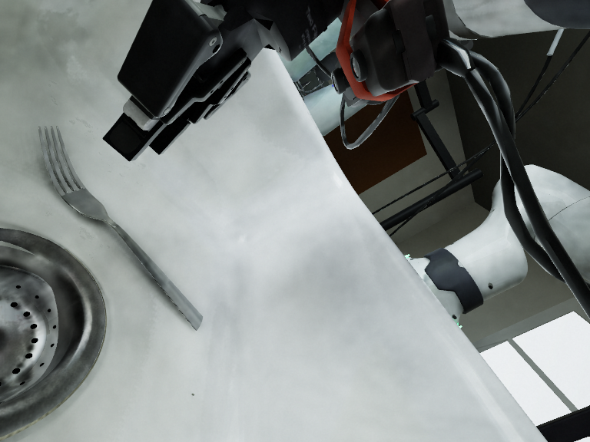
deeper object, point (36, 75) vs point (293, 123): point (293, 123)
point (247, 254) z distance from camera: 38.7 centimetres
point (41, 76) camera depth: 24.6 centimetres
the fork at (87, 201) z distance from camera: 21.9 centimetres
distance the fork at (87, 201) to point (41, 163): 3.9 centimetres
point (210, 335)/point (41, 163) closer to camera: point (41, 163)
